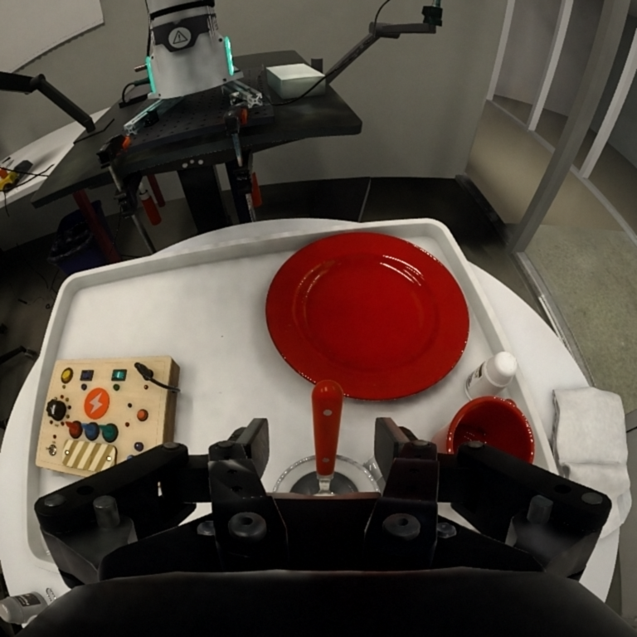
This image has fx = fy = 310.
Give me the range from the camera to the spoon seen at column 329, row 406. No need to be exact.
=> around 7 inches
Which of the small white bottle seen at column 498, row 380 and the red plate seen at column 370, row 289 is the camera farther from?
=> the red plate
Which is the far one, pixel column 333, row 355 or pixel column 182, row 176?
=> pixel column 182, row 176
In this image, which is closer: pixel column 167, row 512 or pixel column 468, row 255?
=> pixel column 167, row 512
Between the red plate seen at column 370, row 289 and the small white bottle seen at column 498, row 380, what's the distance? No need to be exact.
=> around 8 inches
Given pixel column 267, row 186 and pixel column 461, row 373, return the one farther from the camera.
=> pixel column 267, row 186
